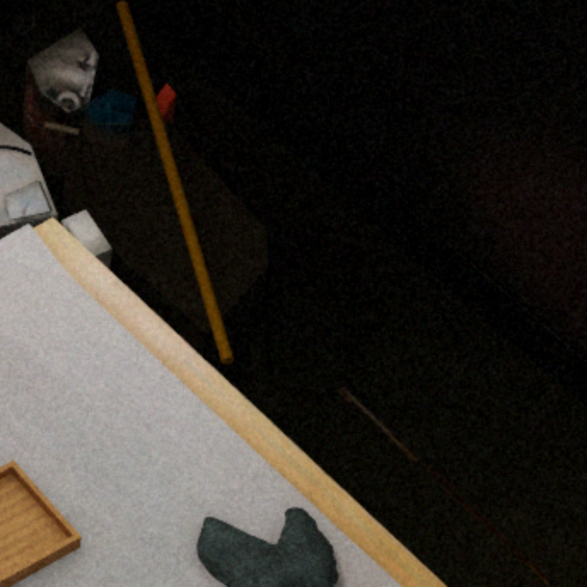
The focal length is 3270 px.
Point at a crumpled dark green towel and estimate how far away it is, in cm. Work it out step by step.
Pixel: (309, 553)
Edge pixels: (196, 546), (332, 546)
Size in pixels = 332 - 196 = 136 px
Actual size ≈ 18.8 cm
Distance from the camera = focal length · actual size / size in pixels = 3270 · 18.8 / 136 = 452.0 cm
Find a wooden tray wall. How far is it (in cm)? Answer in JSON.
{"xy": [46, 560], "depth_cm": 446.5}
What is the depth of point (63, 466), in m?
4.59
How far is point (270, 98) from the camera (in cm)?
603.4
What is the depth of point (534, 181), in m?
5.54
